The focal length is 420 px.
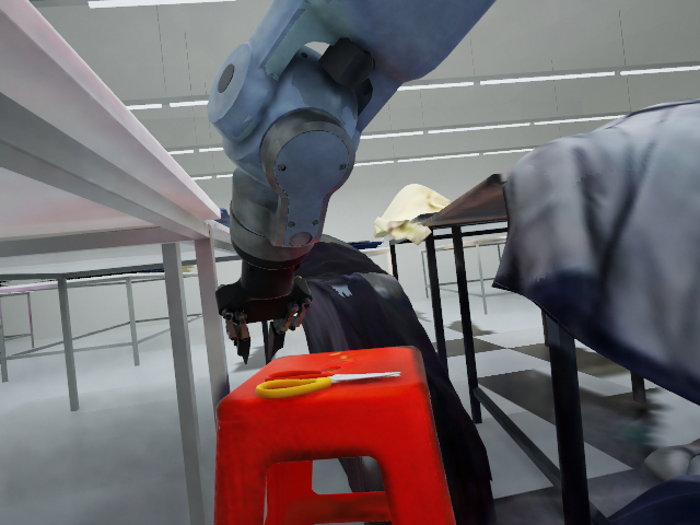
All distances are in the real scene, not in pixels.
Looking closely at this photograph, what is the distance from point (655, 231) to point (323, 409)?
517 millimetres

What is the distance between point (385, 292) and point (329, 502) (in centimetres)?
49.0

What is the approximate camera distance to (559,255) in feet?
1.772

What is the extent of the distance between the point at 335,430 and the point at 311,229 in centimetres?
31.3

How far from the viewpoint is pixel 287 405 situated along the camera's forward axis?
517 millimetres

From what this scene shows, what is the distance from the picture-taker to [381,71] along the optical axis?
0.875ft

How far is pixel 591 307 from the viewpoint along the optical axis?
53.4cm

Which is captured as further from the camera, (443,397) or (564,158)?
(443,397)

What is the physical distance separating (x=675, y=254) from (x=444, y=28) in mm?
529

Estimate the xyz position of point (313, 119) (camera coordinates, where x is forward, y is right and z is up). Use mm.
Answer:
(239, -21, 81)

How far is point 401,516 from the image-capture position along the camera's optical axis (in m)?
0.487

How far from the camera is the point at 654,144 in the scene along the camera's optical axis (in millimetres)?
631

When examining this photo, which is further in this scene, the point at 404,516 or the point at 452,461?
the point at 452,461

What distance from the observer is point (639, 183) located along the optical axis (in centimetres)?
60.4

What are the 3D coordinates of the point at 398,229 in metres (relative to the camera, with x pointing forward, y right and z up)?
(1.690, 0.196, 0.134)

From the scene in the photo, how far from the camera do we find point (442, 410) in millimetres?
855

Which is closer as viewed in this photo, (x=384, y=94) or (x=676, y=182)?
(x=384, y=94)

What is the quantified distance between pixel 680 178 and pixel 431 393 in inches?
21.64

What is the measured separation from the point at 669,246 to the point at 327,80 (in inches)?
22.21

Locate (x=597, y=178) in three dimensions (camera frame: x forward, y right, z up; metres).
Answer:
(0.586, 0.346, 0.117)

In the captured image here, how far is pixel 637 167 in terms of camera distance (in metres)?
0.610

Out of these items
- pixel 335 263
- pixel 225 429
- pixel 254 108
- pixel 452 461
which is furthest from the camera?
pixel 335 263

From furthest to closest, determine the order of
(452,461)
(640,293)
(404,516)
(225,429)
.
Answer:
(452,461) → (640,293) → (225,429) → (404,516)
